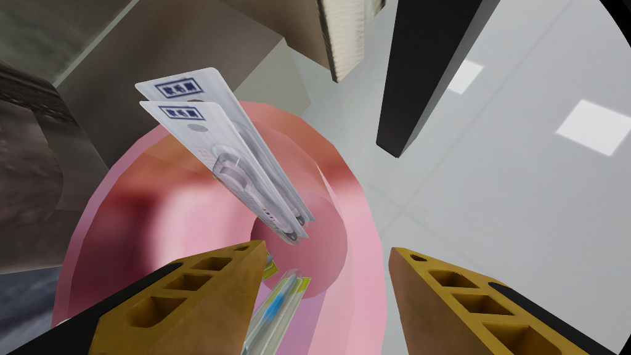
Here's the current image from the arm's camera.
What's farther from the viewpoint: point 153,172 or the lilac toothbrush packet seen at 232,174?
point 153,172
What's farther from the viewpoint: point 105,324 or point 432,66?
point 432,66
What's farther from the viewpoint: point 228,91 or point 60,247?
point 60,247
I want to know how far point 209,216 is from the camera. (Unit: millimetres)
229
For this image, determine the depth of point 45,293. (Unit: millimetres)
179
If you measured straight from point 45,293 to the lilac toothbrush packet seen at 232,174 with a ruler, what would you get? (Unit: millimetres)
239
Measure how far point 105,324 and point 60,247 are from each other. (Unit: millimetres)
223
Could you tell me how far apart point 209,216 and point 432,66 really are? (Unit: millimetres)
262
